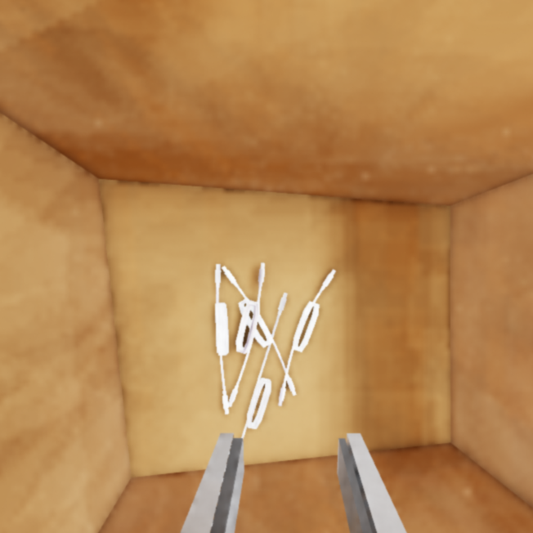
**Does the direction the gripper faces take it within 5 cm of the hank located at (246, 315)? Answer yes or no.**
no

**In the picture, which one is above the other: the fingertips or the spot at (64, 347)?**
the spot at (64, 347)

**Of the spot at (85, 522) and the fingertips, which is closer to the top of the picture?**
the fingertips

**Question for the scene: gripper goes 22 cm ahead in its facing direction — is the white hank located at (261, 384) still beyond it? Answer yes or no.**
yes

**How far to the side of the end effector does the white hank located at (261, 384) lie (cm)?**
left by 3.4 cm

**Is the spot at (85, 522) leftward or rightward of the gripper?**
left

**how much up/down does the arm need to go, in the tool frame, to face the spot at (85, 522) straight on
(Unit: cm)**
down by 23.6 cm

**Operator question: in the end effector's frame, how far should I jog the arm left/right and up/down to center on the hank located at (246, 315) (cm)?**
left by 5.3 cm, down by 5.2 cm

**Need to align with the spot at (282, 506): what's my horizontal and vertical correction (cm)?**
left by 0.4 cm, down by 25.9 cm

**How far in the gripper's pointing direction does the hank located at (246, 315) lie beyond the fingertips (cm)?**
approx. 36.4 cm

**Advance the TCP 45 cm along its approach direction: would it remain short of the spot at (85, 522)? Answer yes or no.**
no

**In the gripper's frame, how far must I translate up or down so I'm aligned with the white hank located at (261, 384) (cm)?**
down by 15.2 cm

